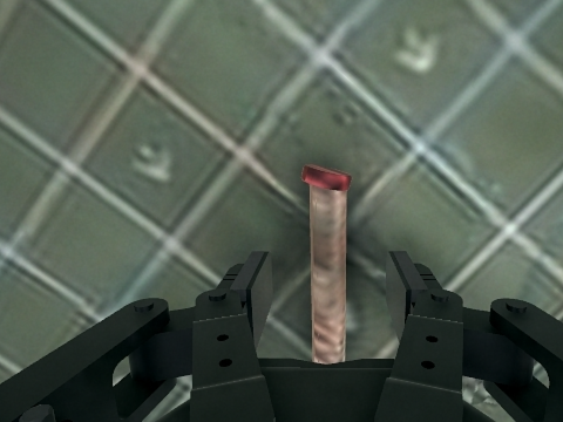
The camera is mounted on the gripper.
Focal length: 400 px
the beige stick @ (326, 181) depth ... 14cm
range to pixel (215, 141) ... 16cm
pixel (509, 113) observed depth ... 14cm
